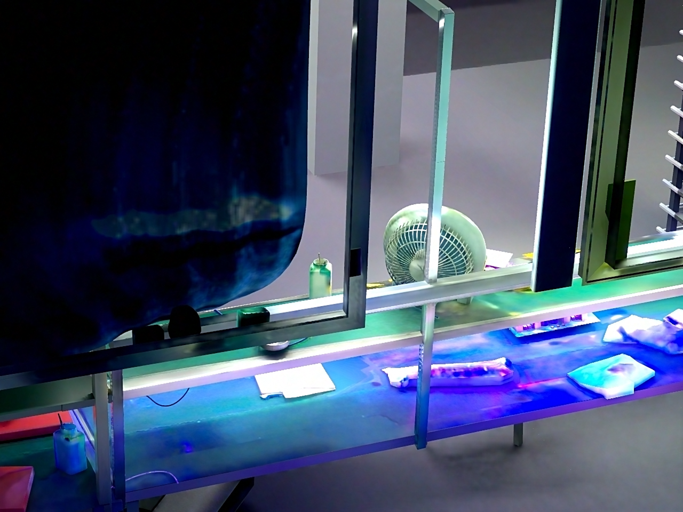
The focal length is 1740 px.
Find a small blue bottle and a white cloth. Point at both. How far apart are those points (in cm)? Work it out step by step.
Small blue bottle: at (63, 441), depth: about 414.0 cm
White cloth: at (636, 330), depth: about 484.7 cm
Offset in the image plane: about 149.8 cm
Depth offset = 484.7 - 414.0 = 70.7 cm
Straight-line distance = sqrt(offset in the image plane^2 + depth offset^2) = sqrt(149.8^2 + 70.7^2) = 165.6 cm
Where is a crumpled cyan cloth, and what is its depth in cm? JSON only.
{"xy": [613, 375], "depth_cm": 458.8}
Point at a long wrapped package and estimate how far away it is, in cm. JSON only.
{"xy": [501, 371], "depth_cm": 461.0}
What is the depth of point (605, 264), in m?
4.20
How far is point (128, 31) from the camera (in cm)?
352.2
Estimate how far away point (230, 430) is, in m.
4.38
